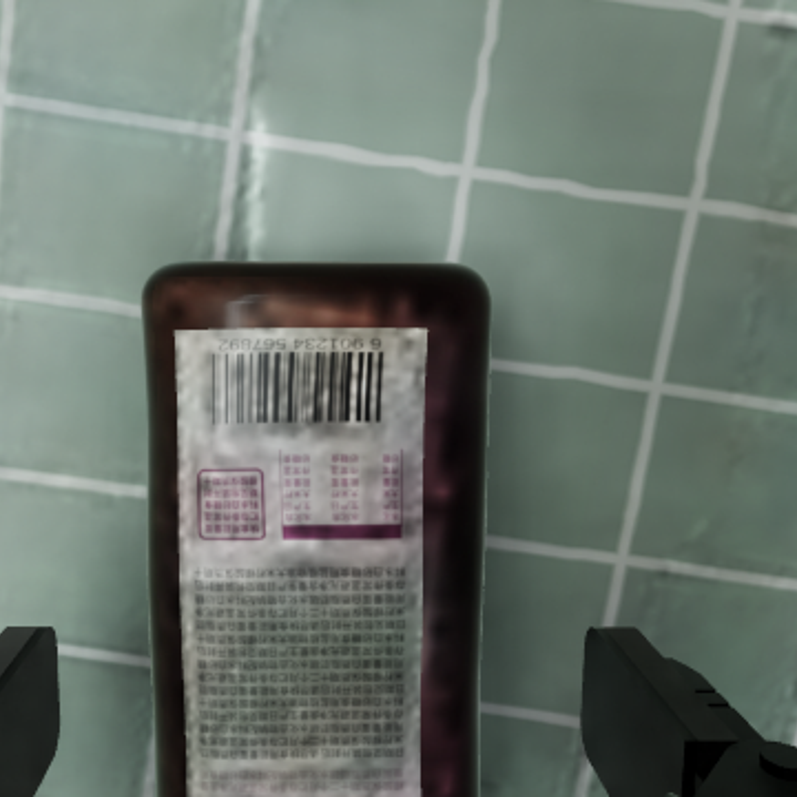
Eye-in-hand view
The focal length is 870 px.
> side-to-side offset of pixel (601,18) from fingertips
Something like 0.057 meters to the right.
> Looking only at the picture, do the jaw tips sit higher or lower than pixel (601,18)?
In the picture, the jaw tips appear lower than pixel (601,18).
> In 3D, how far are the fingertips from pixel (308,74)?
approx 0.115 meters
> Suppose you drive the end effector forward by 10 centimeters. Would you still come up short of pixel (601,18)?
nope
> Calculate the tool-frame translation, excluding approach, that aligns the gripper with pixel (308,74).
Go 0.002 meters to the left and 0.106 meters up.
